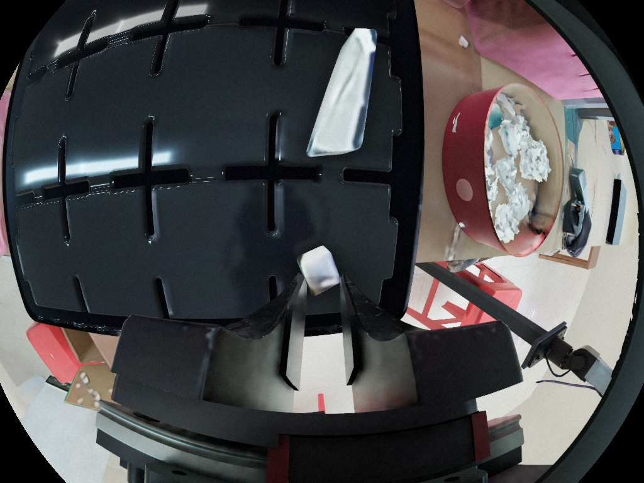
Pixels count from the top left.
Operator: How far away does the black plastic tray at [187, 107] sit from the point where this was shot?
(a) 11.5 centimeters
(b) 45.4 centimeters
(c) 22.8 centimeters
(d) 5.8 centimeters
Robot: (a)
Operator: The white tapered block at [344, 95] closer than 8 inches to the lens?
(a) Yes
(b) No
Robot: (a)
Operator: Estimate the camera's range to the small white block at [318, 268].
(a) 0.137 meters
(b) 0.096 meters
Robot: (a)
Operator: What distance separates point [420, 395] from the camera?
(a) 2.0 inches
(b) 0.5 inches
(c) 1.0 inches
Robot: (c)
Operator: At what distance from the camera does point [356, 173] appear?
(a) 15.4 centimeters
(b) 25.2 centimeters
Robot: (a)
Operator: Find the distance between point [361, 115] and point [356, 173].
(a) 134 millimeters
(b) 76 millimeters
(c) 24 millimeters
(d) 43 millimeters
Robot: (d)
